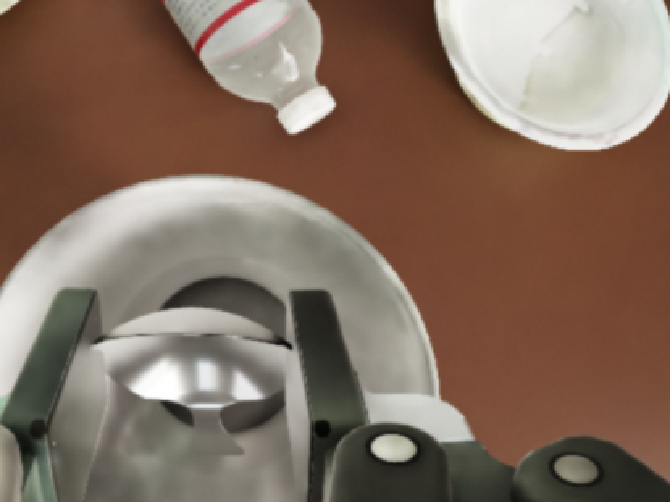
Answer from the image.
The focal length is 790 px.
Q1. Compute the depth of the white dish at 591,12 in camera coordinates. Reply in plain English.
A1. From the viewpoint of this photo, the white dish at 591,12 is 427 millimetres away.

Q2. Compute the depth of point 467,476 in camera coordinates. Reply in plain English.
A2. From the viewpoint of this photo, point 467,476 is 83 millimetres away.

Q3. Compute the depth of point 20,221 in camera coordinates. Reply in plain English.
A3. From the viewpoint of this photo, point 20,221 is 407 millimetres away.

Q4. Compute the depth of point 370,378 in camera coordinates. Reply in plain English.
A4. From the viewpoint of this photo, point 370,378 is 205 millimetres away.

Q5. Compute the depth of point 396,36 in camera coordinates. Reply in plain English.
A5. From the viewpoint of this photo, point 396,36 is 441 millimetres away.

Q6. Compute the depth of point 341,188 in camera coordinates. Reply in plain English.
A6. From the viewpoint of this photo, point 341,188 is 429 millimetres away.

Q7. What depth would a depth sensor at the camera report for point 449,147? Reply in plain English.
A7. The distance between the camera and point 449,147 comes out to 438 millimetres.

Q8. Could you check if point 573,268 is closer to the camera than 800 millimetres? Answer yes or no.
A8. Yes.

